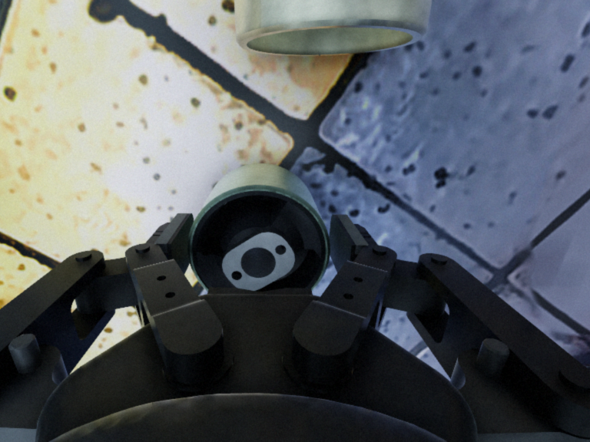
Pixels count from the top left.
- What depth would a depth sensor at the camera report for the greenish-grey cylinder near (x=275, y=221) in cm?
- Close to 12.5 cm.
- Less than 35 cm from the camera: is that where pixel (x=220, y=116) is?
- yes
- Give the depth of pixel (x=545, y=127) relative to the camera. I need it in cm.
- Maybe 17.5 cm.
- Depth estimate for pixel (x=156, y=124), please. I need it in cm.
- Roughly 15.4 cm from the viewpoint.
- Estimate the true distance between pixel (x=169, y=6) and pixel (x=156, y=124). I need it in cm.
- roughly 5.4 cm
- Pixel (x=574, y=51) is how far from the greenish-grey cylinder near (x=275, y=221) in cm?
- Close to 16.8 cm.
- Is the gap between the camera and pixel (x=169, y=6) smaller than 10 cm?
- no
